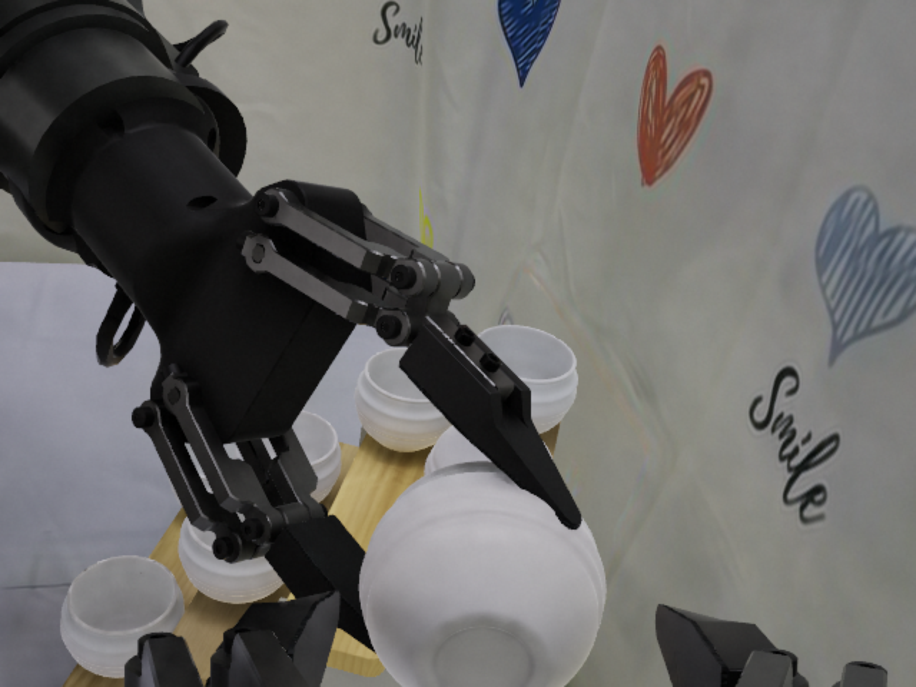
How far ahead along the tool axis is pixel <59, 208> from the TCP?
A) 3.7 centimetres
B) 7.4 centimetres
B)

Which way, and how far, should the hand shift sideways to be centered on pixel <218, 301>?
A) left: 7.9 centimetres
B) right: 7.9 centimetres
A)

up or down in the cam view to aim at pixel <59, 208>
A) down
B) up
B)

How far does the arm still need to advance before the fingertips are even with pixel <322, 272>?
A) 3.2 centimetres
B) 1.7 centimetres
A)

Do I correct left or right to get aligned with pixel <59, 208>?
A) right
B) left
B)

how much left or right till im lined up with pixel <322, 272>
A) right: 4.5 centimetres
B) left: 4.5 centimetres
B)

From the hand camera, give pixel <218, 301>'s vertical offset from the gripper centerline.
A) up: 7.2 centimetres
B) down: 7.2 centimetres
A)

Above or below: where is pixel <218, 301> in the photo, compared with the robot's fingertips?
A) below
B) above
B)

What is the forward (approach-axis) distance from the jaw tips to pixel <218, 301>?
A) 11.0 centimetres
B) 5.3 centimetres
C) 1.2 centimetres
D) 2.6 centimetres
B)

